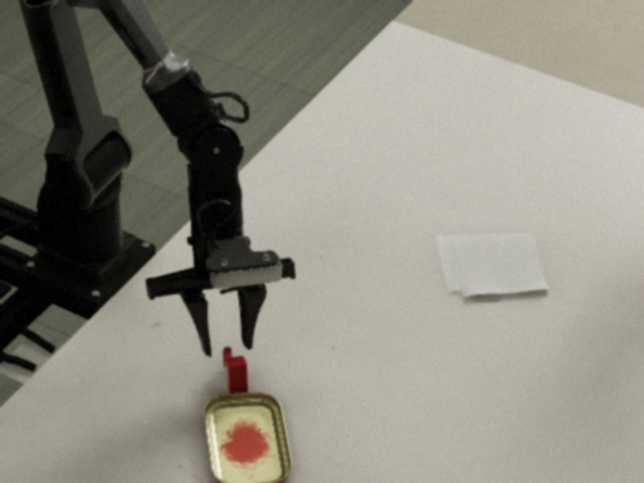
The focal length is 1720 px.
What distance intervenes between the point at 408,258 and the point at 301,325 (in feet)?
0.60

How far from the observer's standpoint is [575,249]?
2.14 meters

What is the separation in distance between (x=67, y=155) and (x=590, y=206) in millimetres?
696

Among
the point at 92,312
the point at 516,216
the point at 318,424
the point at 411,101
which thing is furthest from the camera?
the point at 411,101

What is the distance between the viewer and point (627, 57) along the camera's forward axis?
248.1cm

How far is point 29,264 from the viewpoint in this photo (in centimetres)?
203.7

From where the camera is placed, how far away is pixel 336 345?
1.98 metres

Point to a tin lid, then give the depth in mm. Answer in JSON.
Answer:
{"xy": [253, 433], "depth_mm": 1868}

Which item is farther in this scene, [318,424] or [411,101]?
[411,101]

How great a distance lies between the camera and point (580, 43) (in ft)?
8.21

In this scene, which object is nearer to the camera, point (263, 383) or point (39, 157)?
point (263, 383)

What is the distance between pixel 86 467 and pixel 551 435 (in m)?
0.51

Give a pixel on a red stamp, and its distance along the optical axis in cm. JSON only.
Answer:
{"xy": [240, 371], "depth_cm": 189.3}

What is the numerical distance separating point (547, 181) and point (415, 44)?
13.67 inches

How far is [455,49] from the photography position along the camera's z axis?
2.47 meters

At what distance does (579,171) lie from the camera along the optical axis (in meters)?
2.26

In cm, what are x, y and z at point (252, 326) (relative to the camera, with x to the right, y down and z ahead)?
(-7.7, 9.4, 190.1)

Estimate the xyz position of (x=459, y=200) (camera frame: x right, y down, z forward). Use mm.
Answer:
(176, -52, 2201)

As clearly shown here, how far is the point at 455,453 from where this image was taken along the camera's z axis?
186.3cm
